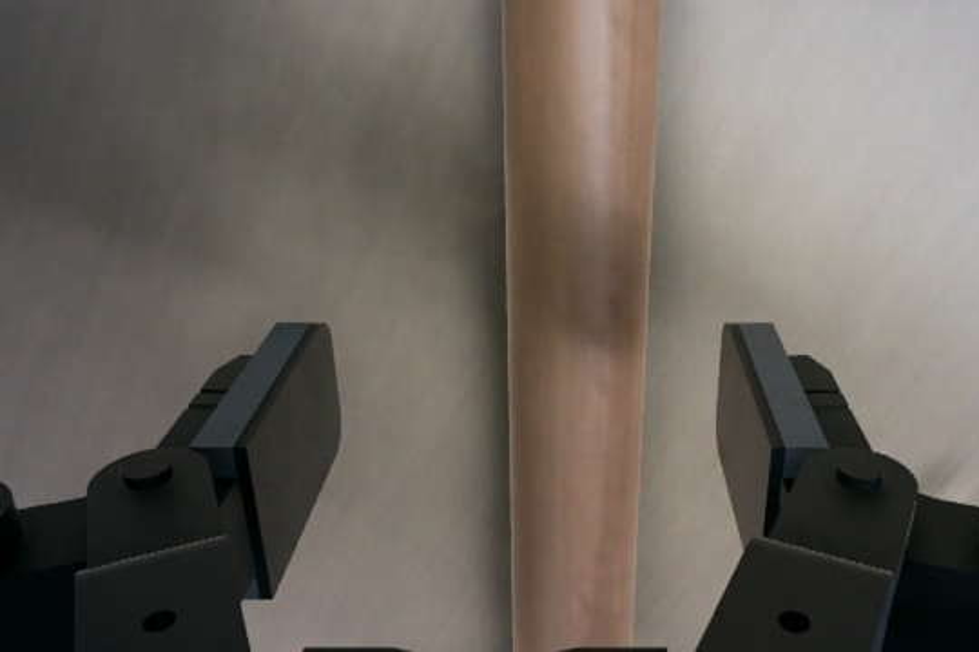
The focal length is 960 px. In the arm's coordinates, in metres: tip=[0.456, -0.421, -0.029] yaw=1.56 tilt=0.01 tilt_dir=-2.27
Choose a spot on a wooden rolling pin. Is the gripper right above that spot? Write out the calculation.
Wooden rolling pin: at (552, 223)
Going straight down, the gripper lands at: (532, 331)
Error right in the picture ~ 0.004 m
Error up in the picture ~ 0.019 m
Picture right, in the arm's axes = (cos(yaw), sin(yaw)) = (cos(1.56), sin(1.56)) = (0.011, 1.000)
Picture up, in the arm's axes = (-sin(yaw), cos(yaw)) = (-1.000, 0.011)
Move = error right * picture right + error up * picture up = 0.004 * (0.011, 1.000) + 0.019 * (-1.000, 0.011) = (-0.019, 0.004) m
Target = tip + move = (0.456, -0.421) + (-0.019, 0.004) = (0.437, -0.417) m
Distance to move = sqrt((-0.019)**2 + 0.004**2) = 0.019 m
Lined up (within 0.02 m)? 0.019 < 0.02, so yes
